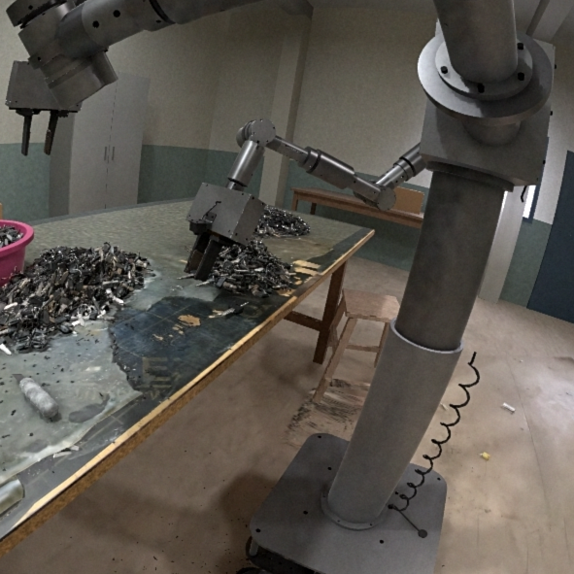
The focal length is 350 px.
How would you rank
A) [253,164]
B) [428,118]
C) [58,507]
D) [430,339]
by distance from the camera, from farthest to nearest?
[253,164] > [430,339] > [428,118] > [58,507]

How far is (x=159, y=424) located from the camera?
1.266ft

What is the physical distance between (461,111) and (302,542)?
0.920m

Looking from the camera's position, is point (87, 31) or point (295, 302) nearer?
point (87, 31)

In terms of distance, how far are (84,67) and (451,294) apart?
0.594 metres

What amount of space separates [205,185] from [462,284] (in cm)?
50.8

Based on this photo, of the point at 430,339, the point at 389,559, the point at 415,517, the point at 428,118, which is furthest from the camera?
the point at 415,517

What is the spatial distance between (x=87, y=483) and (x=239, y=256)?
639mm

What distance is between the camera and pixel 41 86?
439 millimetres

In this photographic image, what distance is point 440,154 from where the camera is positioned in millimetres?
434

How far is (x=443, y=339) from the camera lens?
1.905ft

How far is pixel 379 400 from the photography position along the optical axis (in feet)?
2.183

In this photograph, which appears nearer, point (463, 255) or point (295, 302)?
point (463, 255)

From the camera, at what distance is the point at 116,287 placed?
2.097 ft

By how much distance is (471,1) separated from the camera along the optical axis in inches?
7.94

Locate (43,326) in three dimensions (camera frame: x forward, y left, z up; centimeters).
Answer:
(45.5, 37.7, -6.4)

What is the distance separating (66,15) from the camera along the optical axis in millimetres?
194

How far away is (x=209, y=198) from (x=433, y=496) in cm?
102.3

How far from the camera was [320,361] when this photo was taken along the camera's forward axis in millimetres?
2056

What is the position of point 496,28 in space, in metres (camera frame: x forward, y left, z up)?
(0.223, -0.195, 0.235)

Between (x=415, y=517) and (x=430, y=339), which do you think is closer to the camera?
(x=430, y=339)

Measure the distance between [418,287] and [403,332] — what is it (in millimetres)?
91

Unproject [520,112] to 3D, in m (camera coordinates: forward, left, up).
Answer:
(0.280, -0.244, 0.180)
